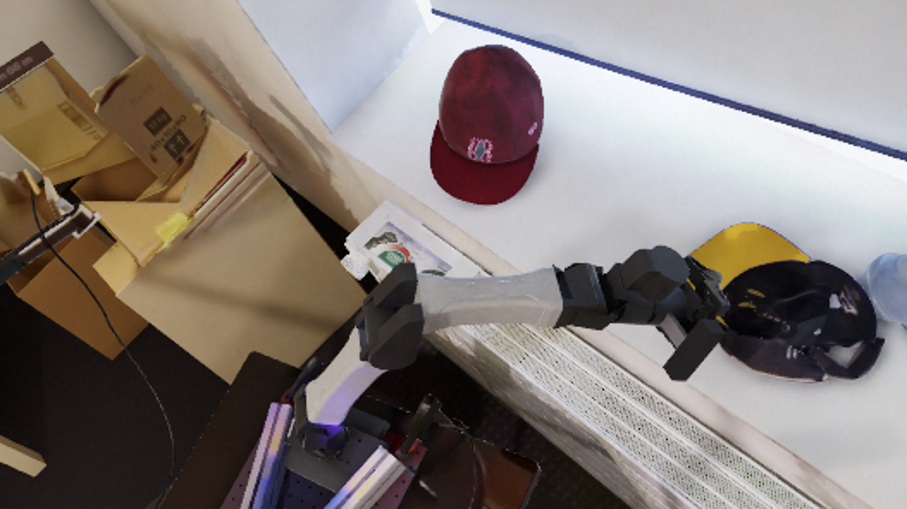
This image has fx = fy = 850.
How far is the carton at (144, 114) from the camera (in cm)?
192.4
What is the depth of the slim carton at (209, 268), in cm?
208.2
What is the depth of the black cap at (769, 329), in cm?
124.5
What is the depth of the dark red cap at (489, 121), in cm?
147.1
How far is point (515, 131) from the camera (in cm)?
144.7
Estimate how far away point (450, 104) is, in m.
1.436
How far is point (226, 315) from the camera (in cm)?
219.3
